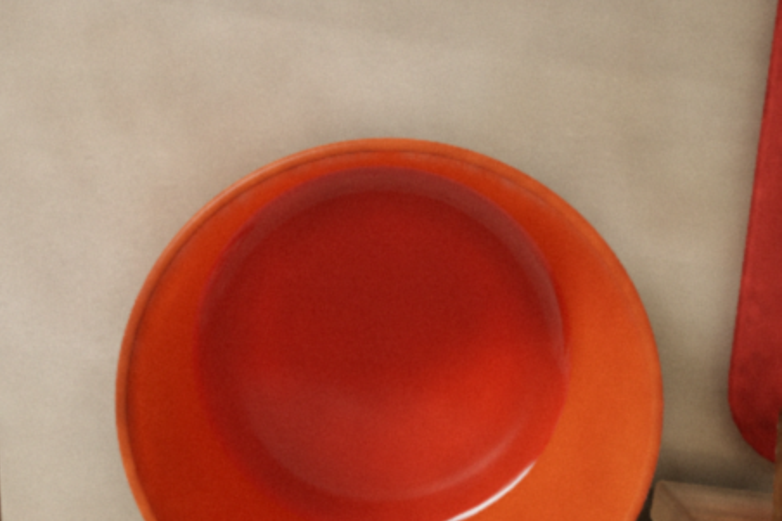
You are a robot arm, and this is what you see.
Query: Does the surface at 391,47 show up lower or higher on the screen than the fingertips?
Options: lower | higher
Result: higher
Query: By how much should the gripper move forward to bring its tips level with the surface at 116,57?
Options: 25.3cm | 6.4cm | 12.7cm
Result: 6.4cm
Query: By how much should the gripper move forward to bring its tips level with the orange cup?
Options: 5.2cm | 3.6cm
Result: 5.2cm
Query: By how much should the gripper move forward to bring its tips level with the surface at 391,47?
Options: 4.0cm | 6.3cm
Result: 6.3cm
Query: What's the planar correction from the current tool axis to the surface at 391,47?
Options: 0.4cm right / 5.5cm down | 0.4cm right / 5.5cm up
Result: 0.4cm right / 5.5cm up
